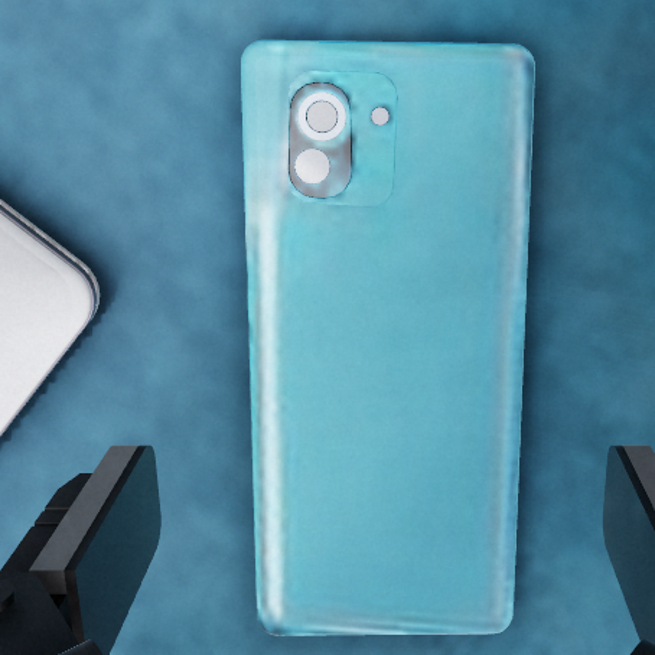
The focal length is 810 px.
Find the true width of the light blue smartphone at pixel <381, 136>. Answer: 7.4 centimeters
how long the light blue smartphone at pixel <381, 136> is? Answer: 16.2 centimeters
